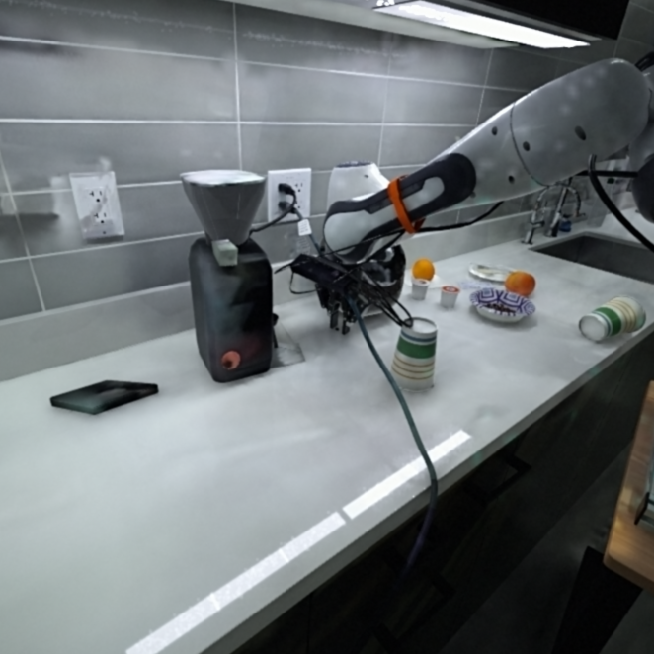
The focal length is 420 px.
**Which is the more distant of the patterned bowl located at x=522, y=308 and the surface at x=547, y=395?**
the patterned bowl located at x=522, y=308

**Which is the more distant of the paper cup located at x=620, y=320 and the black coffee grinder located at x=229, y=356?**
the paper cup

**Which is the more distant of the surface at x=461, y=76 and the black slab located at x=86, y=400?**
the surface at x=461, y=76

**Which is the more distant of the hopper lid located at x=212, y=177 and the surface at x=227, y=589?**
the hopper lid located at x=212, y=177

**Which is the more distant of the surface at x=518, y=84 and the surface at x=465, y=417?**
the surface at x=518, y=84

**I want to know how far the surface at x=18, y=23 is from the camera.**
It's 56 cm away.

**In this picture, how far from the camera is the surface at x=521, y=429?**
Roughly 72 cm.

